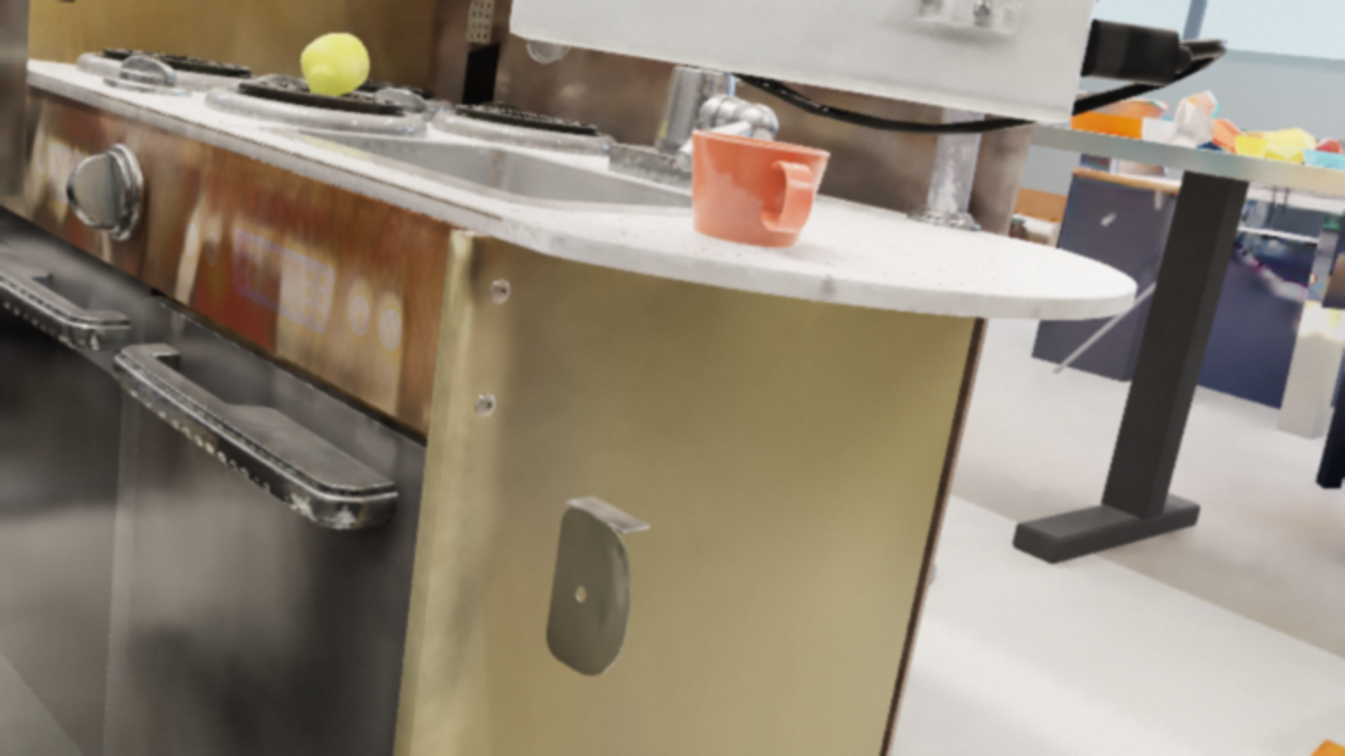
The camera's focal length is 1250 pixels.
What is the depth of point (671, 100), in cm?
73.1
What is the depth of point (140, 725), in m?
0.763
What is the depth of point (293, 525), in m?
0.616
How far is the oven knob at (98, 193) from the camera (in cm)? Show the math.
Real span ≈ 4.3 cm
Edges: (98, 154), (98, 229)
Span in the image = 229 − 154 = 75 px
Distance = focal length × real span / span in the image = 1250 × 4.3 / 75 = 71.7 cm
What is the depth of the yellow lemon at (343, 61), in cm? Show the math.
Real span ≈ 4.3 cm
Edges: (303, 75), (367, 53)
Span in the image = √((367 − 303)² + (75 − 53)²) = 68 px
Distance = focal length × real span / span in the image = 1250 × 4.3 / 68 = 79.0 cm
